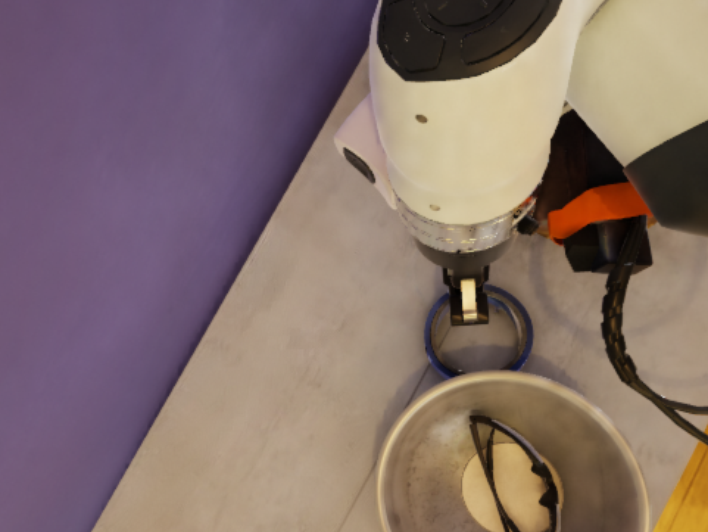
**Question:** Looking at this photo, what's the depth of the surface at (199, 370) in cm? Round it.
**Answer:** 64 centimeters

**Question:** Does the gap between the lens and the black sunglasses @ (545, 500) exceed 40 centimeters? Answer yes or no.
**Answer:** yes

**Question:** Distance of the surface at (274, 264) from the lens in cm? Round it.
**Answer:** 67 centimeters

**Question:** Depth of the surface at (192, 171) from the viewer in cm? Round it.
**Answer:** 54 centimeters

**Question:** distance the surface at (199, 370) and the black sunglasses @ (545, 500)
Use cm. Round it.
**Answer:** 35 centimeters

**Question:** How far does the surface at (470, 397) lie from the point of view of this shot in cm? Round it.
**Answer:** 55 centimeters

**Question:** Depth estimate for the surface at (542, 117), please. Use cm. Round it.
**Answer:** 29 centimeters

